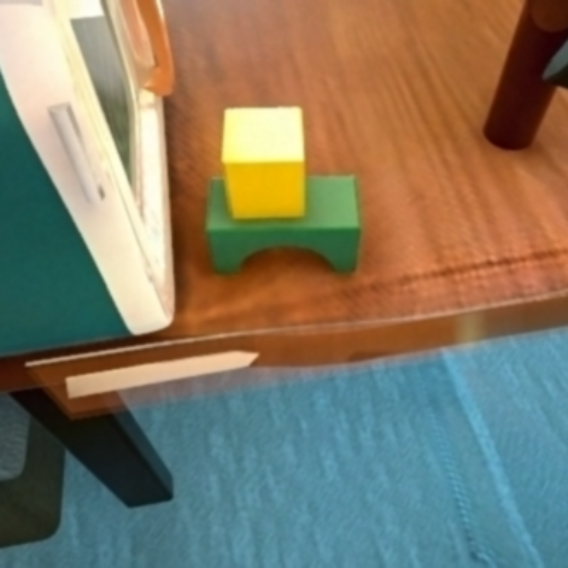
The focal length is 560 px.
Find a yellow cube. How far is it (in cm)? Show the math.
Pixel: (267, 186)
Endpoints: (263, 107), (263, 218)
Size in pixels = 218 − 107 = 111 px
Real size ≈ 4.1 cm
Depth = focal length × real size ÷ size in pixels = 560 × 4.1 ÷ 111 = 20.7 cm
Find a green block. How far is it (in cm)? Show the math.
Pixel: (340, 202)
Endpoints: (206, 226), (360, 224)
Size in pixels = √((360 − 206)² + (226 − 224)²) = 154 px
Real size ≈ 6.0 cm
Depth = focal length × real size ÷ size in pixels = 560 × 6.0 ÷ 154 = 21.8 cm
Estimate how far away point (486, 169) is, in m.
0.28
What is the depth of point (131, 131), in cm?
24.7
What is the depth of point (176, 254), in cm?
24.6
